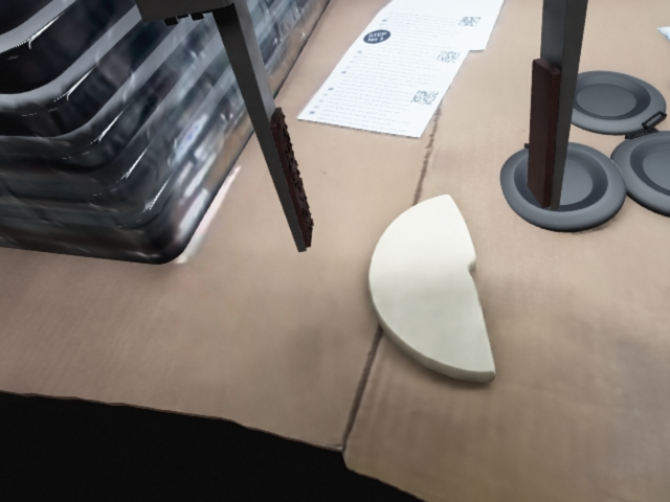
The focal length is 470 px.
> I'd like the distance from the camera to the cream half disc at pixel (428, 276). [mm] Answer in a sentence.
The picture puts the cream half disc at pixel (428, 276) at a depth of 221 mm.
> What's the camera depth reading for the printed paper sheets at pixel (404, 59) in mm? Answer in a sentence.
The printed paper sheets at pixel (404, 59) have a depth from the camera of 357 mm.
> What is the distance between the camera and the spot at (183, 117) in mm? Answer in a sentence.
The estimated depth of the spot at (183, 117) from the camera is 264 mm.
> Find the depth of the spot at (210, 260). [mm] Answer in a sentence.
Along the camera's viewing axis, the spot at (210, 260) is 268 mm out.
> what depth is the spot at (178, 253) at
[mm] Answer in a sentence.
The distance between the camera and the spot at (178, 253) comes out to 274 mm.
